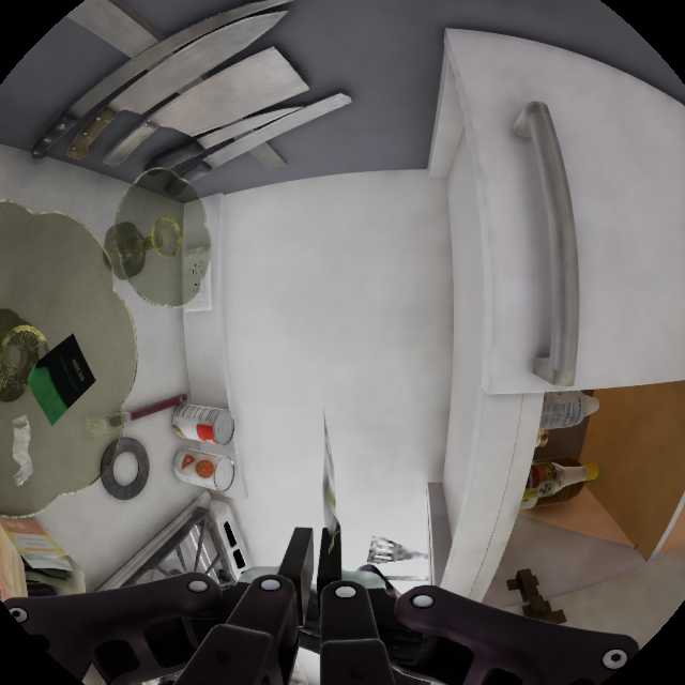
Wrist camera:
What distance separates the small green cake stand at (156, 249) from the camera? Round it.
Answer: 0.35 m
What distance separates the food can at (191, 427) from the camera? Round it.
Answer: 0.50 m
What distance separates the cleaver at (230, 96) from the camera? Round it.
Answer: 0.22 m
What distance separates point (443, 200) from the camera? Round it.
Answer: 0.45 m
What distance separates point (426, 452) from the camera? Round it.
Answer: 0.52 m
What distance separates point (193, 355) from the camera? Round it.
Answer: 0.57 m
